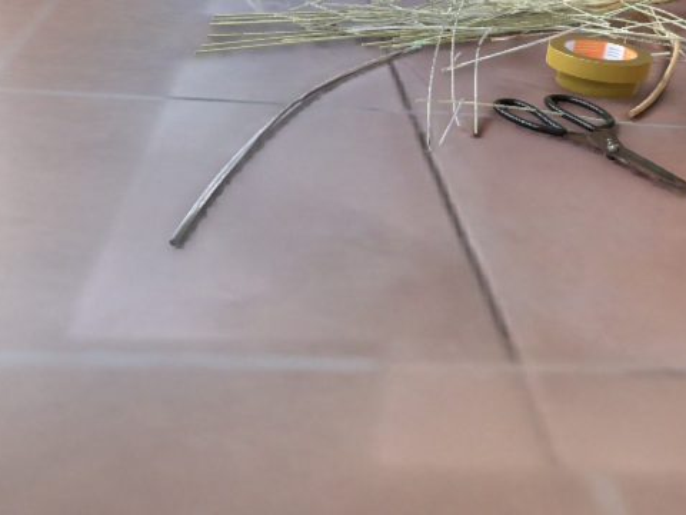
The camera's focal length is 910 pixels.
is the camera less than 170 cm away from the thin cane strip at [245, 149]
Yep.

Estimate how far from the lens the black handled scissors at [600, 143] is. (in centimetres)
78.0 cm.

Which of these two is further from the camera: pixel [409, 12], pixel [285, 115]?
Pixel [409, 12].

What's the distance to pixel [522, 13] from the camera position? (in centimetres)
114.0 cm.

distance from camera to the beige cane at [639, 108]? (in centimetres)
88.4 cm.

